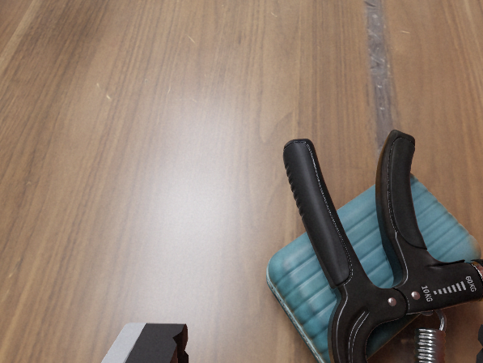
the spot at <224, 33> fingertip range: 33 centimeters
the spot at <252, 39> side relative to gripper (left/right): left
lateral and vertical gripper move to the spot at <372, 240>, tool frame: 5 centimeters right, then 2 centimeters down
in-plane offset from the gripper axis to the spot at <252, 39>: 3 centimeters left, then 12 centimeters up
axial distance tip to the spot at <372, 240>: 12 centimeters
